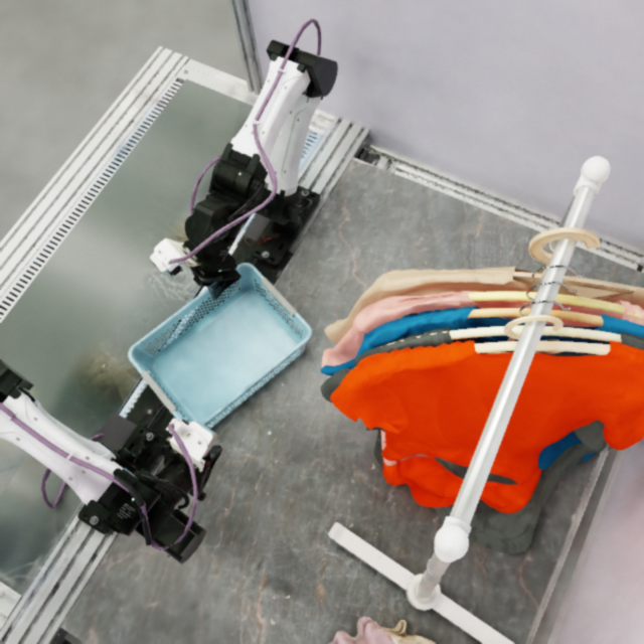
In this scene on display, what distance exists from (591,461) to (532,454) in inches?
5.85

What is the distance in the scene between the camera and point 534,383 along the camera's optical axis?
887mm

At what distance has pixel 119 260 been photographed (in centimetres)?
145.6

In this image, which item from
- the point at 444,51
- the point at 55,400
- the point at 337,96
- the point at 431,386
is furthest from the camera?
the point at 337,96

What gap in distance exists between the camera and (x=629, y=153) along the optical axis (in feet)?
4.034

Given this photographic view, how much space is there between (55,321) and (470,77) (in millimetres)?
972

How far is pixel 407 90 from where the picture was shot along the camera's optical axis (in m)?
1.382

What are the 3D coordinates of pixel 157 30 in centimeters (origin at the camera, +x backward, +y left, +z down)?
(-276.4, 68.2, -120.8)

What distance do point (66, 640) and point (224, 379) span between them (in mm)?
548

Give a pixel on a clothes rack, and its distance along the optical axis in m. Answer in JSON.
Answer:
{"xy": [431, 595], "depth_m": 1.117}

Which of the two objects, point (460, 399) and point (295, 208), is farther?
point (295, 208)

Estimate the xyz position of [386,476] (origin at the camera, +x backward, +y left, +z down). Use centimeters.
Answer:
(-123.1, -12.0, 28.5)

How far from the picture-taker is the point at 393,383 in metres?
0.908

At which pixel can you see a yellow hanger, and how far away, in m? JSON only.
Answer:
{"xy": [582, 301], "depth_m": 0.848}

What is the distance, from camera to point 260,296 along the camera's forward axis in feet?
4.576

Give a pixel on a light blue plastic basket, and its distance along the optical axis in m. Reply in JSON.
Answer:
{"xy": [247, 339], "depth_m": 1.365}

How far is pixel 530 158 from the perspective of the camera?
137.2 cm

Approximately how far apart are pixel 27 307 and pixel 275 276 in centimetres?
53.3

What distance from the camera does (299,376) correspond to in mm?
1332

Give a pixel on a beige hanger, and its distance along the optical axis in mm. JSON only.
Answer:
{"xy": [533, 250], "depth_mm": 826}

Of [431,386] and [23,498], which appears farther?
[23,498]

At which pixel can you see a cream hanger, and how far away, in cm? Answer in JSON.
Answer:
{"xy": [608, 336], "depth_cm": 84.1}

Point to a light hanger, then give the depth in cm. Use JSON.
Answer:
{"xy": [542, 346], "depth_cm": 82.0}
